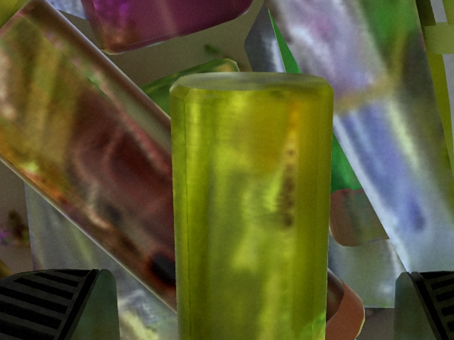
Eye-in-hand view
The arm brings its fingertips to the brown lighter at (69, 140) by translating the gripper 3 cm left, 2 cm up and 2 cm forward.
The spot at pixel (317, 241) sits 12 cm from the camera.
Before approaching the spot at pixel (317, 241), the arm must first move 1 cm right and 1 cm up.
